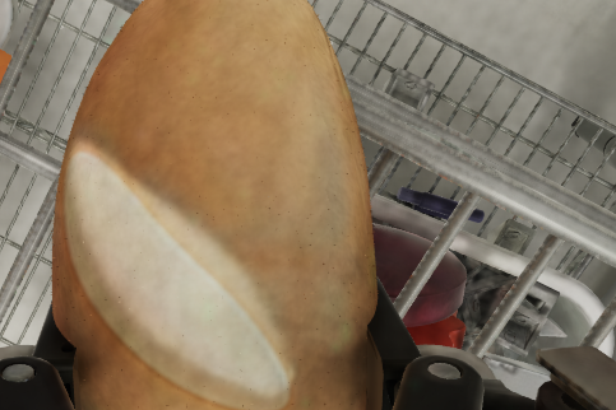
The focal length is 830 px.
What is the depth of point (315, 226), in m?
0.135
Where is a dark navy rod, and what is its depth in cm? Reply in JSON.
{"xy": [430, 200], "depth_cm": 76.1}
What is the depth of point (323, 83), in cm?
13.9
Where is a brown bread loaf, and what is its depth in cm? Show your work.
Position in the image: (204, 131)
Edge pixels: (57, 186), (368, 186)
Size in pixels = 368 - 57 = 311 px
True size ~ 5.3 cm
Distance from the camera = focal length * true size / size in pixels = 830 * 5.3 / 311 = 14.1 cm
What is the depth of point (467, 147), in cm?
19.3
